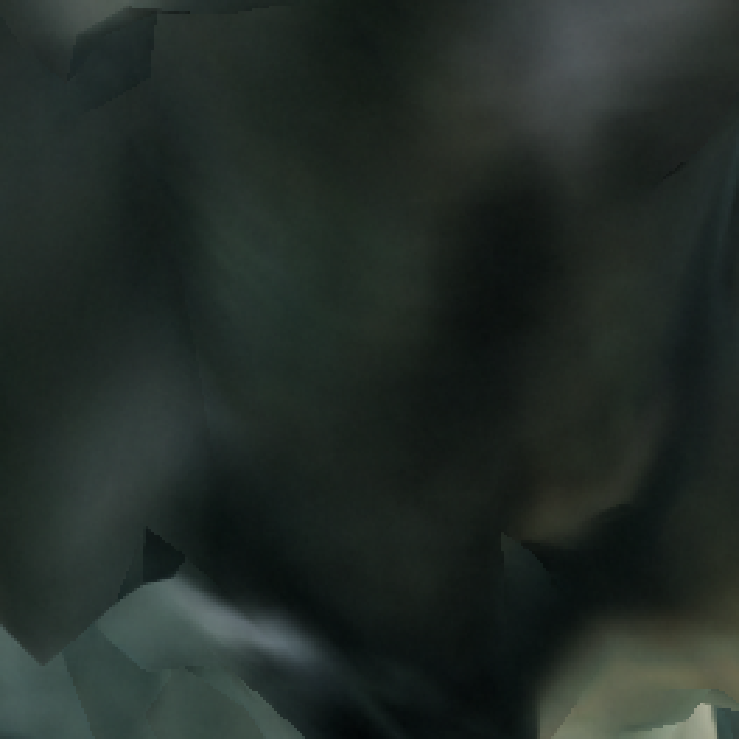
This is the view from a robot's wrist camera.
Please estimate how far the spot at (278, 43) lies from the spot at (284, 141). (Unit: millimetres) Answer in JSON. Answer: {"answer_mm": 6}
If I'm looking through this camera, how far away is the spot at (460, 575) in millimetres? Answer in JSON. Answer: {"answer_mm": 90}
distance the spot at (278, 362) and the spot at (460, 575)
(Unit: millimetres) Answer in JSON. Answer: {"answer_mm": 17}
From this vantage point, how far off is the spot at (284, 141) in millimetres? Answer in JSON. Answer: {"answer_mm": 85}
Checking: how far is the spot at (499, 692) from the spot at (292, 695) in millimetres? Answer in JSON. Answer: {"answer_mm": 17}
